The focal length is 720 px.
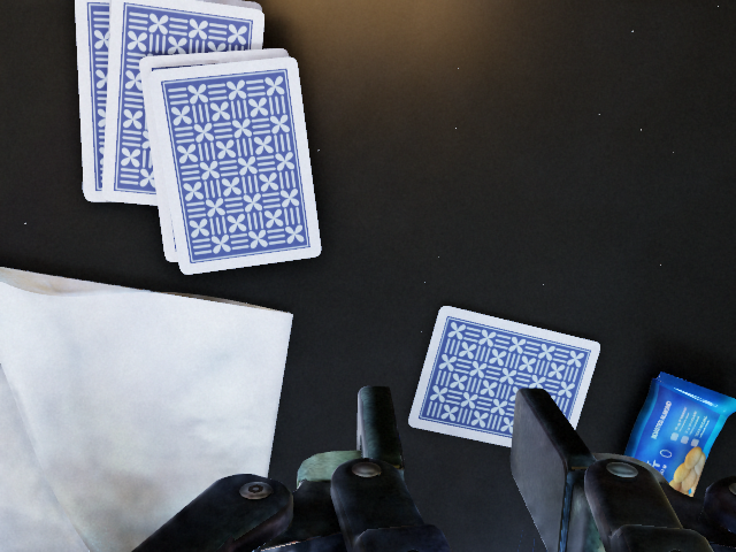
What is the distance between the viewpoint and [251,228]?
32.1 centimetres

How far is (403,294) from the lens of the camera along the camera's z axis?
1.147 feet

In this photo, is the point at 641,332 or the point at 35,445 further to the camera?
the point at 641,332

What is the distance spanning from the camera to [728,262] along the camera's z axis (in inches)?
14.76

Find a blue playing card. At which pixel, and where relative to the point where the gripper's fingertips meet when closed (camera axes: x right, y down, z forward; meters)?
(464,396), offset (0.029, 0.025, 0.194)

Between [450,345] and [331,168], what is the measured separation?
0.341 ft

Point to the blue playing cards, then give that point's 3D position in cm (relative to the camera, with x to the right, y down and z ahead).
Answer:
(227,112), at (-6.1, -7.1, 31.2)

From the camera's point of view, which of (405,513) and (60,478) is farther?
(60,478)

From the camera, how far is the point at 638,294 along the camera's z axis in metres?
0.370

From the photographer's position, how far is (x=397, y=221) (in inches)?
13.52

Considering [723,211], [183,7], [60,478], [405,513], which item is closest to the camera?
[405,513]

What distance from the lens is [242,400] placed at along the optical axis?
0.343m

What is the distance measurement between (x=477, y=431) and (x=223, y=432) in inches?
4.97

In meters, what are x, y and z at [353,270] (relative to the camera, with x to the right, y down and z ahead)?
(-0.007, -0.002, 0.344)

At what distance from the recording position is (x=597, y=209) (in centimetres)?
35.9

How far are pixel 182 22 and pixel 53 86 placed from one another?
62 millimetres

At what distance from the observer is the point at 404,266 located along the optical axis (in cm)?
34.7

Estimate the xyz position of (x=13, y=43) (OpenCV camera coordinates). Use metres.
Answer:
(-0.150, -0.098, 0.305)

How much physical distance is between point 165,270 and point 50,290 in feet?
0.162
